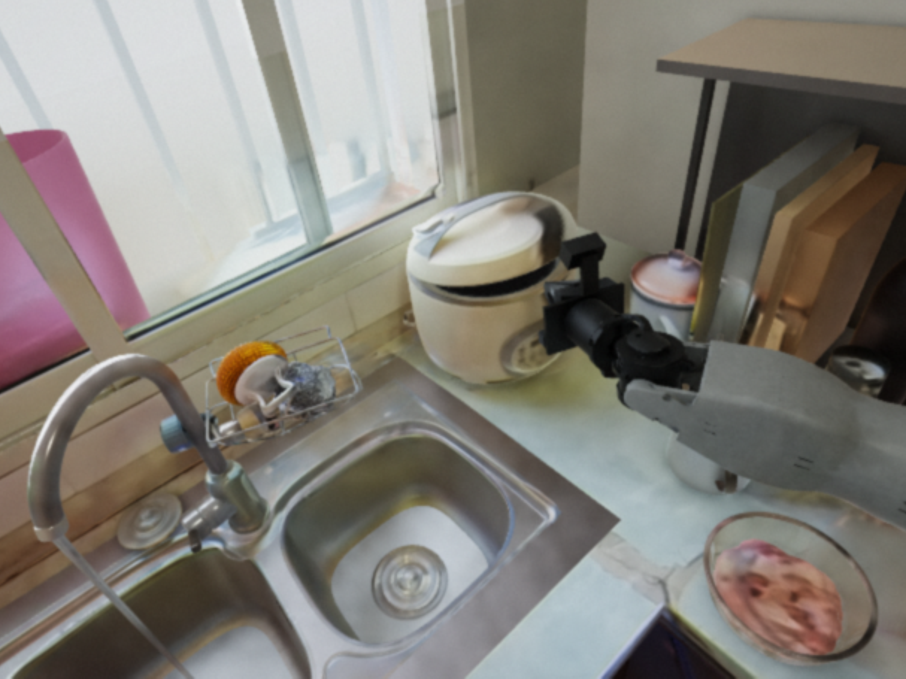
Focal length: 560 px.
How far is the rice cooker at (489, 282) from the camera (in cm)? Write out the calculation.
True size: about 29.2 cm
Edge pixels: (485, 383), (494, 192)
Size in the image = sqrt((494 - 485)^2 + (383 - 192)^2) = 191 px
Depth = focal length * true size / size in the image = 560 * 29.2 / 191 = 85.6 cm
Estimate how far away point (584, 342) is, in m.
0.612
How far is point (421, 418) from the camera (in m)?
0.862
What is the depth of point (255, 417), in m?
0.629
